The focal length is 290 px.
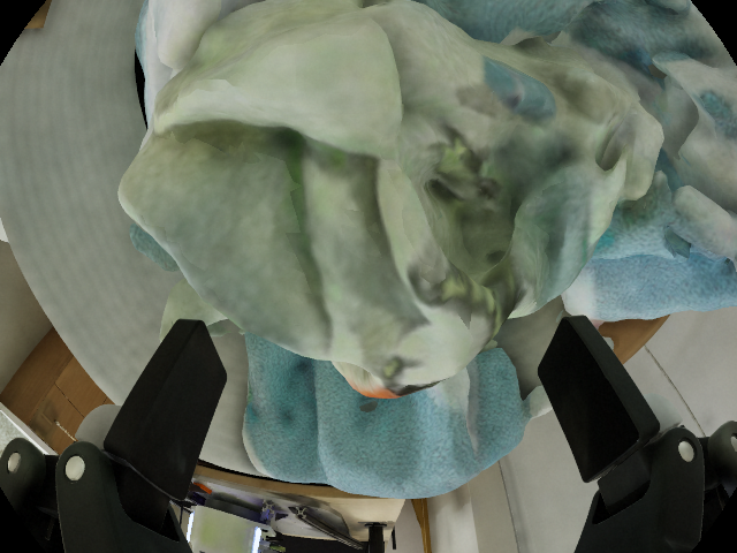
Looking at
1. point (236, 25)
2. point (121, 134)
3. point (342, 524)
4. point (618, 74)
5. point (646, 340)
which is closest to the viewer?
point (236, 25)

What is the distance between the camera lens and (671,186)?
0.07 metres

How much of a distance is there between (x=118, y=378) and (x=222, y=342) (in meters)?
0.10

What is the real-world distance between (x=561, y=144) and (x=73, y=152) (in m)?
0.23

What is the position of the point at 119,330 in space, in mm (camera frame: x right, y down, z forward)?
(-159, 34, 137)

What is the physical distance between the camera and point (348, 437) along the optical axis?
0.15 m

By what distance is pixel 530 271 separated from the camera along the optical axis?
0.07 m

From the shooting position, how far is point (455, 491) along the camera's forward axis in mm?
954

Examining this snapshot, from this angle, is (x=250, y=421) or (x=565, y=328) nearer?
(x=565, y=328)

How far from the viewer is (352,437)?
15.4 centimetres

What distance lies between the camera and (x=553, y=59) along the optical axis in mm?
83

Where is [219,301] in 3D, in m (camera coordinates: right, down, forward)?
(-0.031, 0.005, 0.055)

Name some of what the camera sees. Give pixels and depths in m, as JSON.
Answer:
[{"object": "pale green cloth", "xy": [316, 135], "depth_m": 0.051}]

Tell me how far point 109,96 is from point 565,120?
0.827 feet

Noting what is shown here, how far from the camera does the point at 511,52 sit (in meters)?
0.07

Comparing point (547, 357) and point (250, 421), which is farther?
point (250, 421)

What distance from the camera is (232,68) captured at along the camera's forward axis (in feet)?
0.13

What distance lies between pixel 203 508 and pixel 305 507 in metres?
0.21
